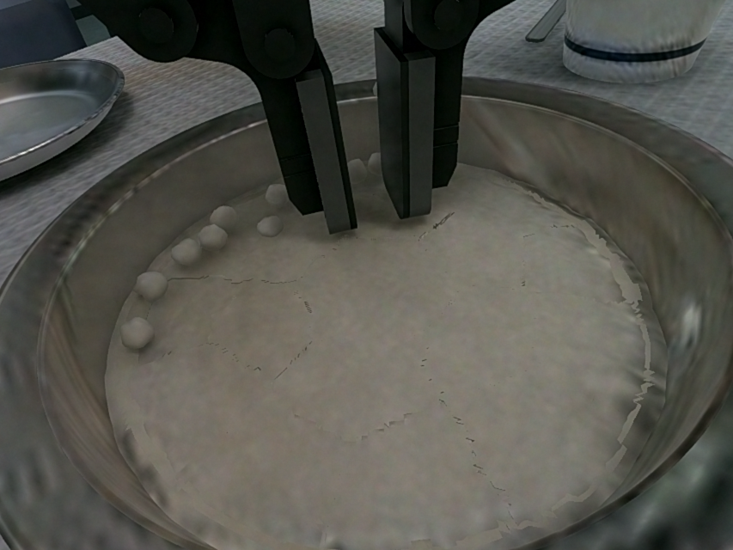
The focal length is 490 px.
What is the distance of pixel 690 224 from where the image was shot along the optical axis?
8.8cm

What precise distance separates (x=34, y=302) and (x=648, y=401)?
104 millimetres

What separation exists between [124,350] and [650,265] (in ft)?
0.347

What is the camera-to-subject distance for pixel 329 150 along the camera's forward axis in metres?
0.097

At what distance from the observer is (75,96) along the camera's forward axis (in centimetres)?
26.4

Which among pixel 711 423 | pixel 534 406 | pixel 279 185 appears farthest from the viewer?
pixel 279 185

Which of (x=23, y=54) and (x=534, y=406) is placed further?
(x=23, y=54)

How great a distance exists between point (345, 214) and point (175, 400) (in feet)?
0.167

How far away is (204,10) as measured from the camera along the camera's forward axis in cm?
8.0

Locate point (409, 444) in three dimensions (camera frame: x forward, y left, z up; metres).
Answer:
(0.076, -0.007, -0.026)

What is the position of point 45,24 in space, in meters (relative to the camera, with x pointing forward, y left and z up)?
(0.445, 0.298, 0.232)

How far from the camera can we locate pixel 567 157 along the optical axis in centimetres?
11.7

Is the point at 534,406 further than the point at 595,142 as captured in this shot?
No

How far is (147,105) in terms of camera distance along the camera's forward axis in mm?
247

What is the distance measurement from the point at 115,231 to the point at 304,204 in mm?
42

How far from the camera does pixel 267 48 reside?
0.080 m

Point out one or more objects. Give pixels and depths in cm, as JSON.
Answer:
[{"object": "whitish food", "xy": [347, 278], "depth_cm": 10.4}]

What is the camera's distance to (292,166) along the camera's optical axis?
4.01 inches
